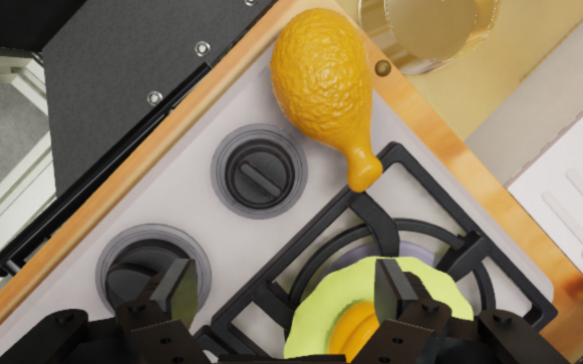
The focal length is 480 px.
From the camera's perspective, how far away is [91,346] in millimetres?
131

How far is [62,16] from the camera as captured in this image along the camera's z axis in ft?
2.121

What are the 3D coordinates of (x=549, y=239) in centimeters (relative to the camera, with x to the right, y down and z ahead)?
(16.1, 3.6, 30.3)

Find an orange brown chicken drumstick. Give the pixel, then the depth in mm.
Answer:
[339,113], 219 mm

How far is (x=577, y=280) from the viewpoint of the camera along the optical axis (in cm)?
31.1

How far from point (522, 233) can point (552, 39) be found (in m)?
0.171

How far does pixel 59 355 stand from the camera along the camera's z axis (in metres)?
0.119

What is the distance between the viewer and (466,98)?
0.375 m

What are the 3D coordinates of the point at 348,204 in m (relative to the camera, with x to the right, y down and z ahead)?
(0.030, 0.012, 0.254)

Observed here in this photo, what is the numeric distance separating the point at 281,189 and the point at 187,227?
61 millimetres

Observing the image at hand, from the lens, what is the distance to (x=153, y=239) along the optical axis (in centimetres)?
26.2

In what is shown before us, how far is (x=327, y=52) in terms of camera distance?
21.0cm

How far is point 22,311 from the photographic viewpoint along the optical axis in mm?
272

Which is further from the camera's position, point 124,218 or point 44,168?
point 44,168

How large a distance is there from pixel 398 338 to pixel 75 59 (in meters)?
0.646

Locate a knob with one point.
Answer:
(265,158)

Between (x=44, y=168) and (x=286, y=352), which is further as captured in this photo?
(x=44, y=168)

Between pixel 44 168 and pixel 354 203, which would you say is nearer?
pixel 354 203

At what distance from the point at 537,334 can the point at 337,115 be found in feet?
0.408
